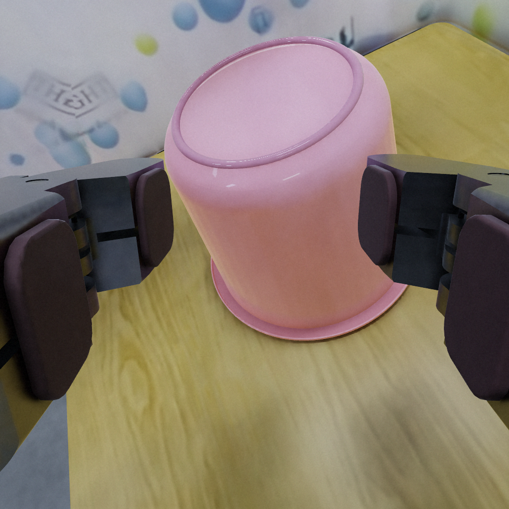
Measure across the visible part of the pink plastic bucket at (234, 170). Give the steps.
True size ≈ 24.3 cm
Opposite edges: (266, 41), (303, 340)
Apparent size = √((303 - 266)² + (340 - 41)²) = 301 px
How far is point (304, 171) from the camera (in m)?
0.216
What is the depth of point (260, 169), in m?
0.220
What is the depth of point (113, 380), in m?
0.374
